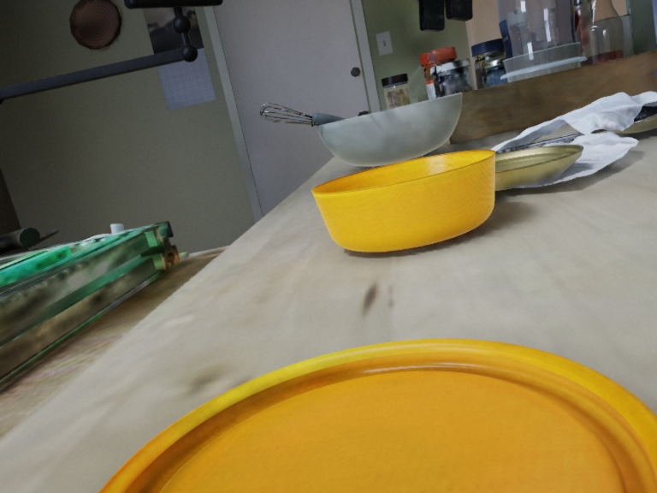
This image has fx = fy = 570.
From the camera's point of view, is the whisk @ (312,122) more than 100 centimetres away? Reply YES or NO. NO.
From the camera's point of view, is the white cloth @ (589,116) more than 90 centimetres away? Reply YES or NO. NO.
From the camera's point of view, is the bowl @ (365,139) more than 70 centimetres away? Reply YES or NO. NO.
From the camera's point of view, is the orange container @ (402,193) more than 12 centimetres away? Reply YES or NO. YES.
